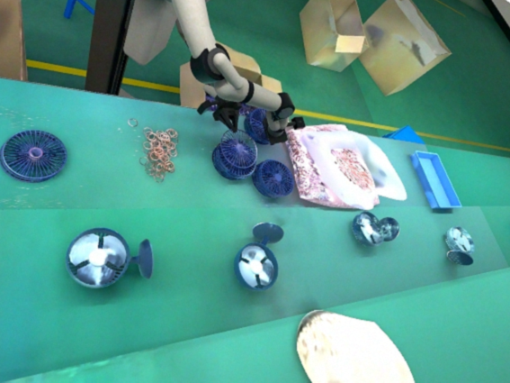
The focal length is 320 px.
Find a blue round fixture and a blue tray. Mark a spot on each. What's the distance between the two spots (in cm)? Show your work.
Blue round fixture: at (96, 273), depth ≈ 76.4 cm
Blue tray: at (434, 183), depth ≈ 176.4 cm
Gap in the image plane ≈ 147.0 cm
Depth gap = 176.4 − 76.4 = 100.0 cm
Distance = √(gap in the image plane² + depth gap²) = √(147.0² + 100.0²) = 177.8 cm
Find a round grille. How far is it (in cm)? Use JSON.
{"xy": [40, 151], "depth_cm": 84.1}
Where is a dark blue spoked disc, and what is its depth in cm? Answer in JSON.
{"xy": [237, 143], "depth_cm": 109.0}
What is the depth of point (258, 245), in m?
1.007
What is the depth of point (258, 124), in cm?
123.4
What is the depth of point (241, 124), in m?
1.253
